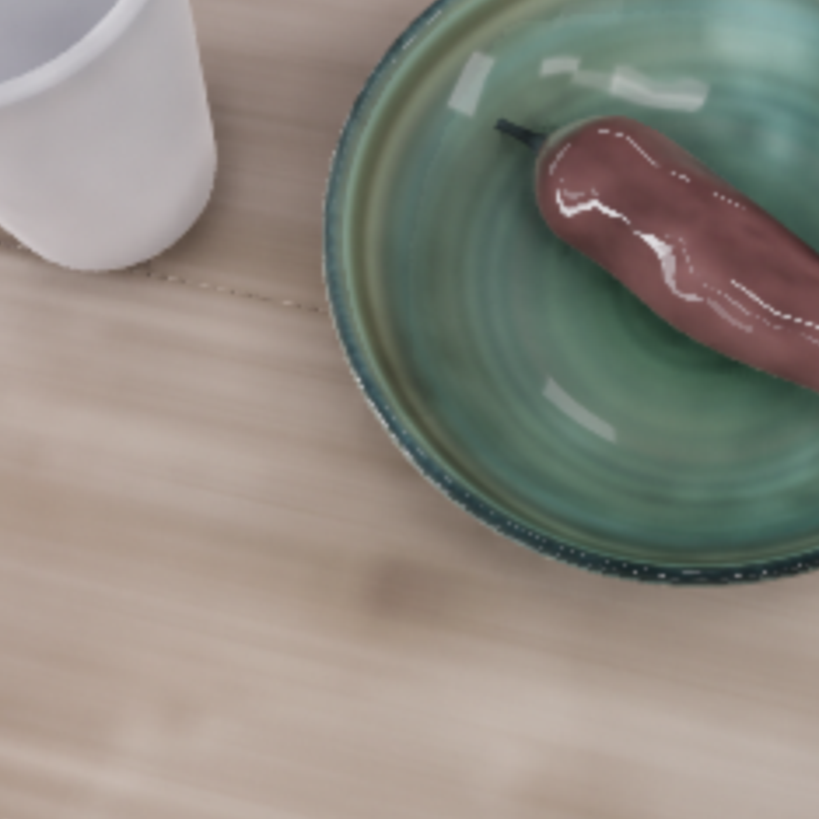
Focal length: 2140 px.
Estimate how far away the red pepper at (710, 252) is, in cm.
58.2
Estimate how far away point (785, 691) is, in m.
0.560
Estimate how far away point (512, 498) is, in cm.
55.1
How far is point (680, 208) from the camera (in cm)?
58.0
